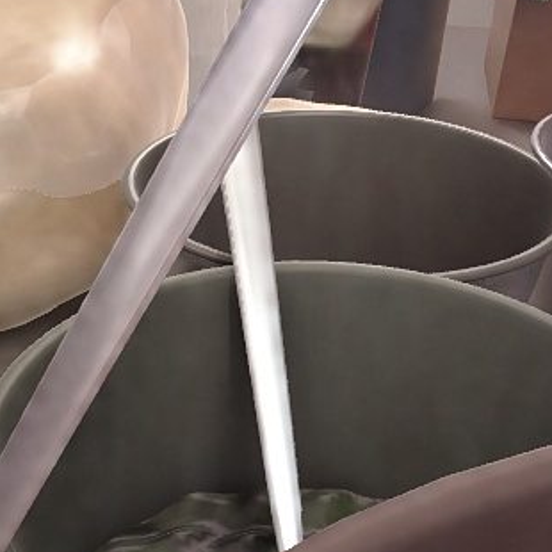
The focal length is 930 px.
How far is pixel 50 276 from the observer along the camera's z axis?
13.30 inches

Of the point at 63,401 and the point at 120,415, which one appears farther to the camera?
the point at 120,415

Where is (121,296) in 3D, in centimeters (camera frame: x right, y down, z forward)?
(-2.3, 0.3, 13.6)

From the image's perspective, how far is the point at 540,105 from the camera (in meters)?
1.488

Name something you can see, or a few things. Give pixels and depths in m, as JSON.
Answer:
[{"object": "long steel spoon", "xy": [269, 374], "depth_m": 0.216}]

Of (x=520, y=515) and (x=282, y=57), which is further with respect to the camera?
(x=282, y=57)

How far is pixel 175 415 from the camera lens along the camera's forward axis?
23.4 centimetres

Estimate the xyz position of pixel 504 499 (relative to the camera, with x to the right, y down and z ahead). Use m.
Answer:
(0.023, 0.023, 0.095)

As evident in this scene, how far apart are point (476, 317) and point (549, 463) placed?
0.126 meters

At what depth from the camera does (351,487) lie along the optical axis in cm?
25.1

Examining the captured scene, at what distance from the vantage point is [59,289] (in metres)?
0.346

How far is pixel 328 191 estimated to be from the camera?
359 millimetres

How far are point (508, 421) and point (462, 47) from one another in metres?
1.759

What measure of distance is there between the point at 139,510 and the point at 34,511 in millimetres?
48

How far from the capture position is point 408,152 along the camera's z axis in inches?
13.70

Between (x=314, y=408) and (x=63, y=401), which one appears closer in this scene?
(x=63, y=401)

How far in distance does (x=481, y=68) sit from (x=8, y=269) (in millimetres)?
1553

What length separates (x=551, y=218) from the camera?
0.293 metres
